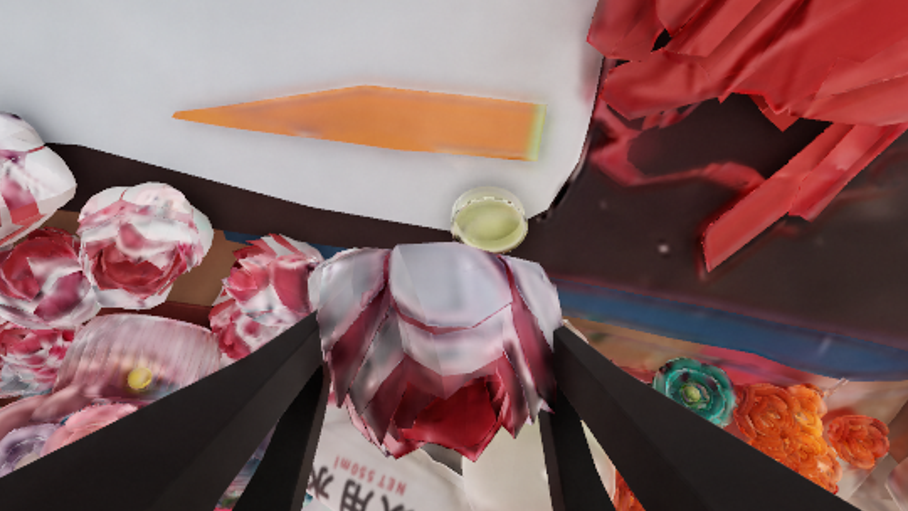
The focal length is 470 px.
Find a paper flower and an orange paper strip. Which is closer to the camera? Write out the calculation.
Paper flower: pixel (426, 363), depth ≈ 8.6 cm
Orange paper strip: pixel (370, 108), depth ≈ 18.5 cm
Compare the depths: 8.6 < 18.5
Closer: paper flower
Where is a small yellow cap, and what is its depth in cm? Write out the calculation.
Pixel: (476, 221)
Edges: (452, 207), (527, 229)
Size in the image = √((527 − 452)² + (229 − 207)²) = 78 px
Actual size ≈ 3.5 cm
Distance = focal length × actual size / size in the image = 470 × 3.5 / 78 = 21.1 cm
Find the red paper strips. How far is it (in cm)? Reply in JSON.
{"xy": [824, 29], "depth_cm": 13.1}
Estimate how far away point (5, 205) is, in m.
0.173
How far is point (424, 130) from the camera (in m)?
0.190
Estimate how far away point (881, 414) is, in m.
0.322
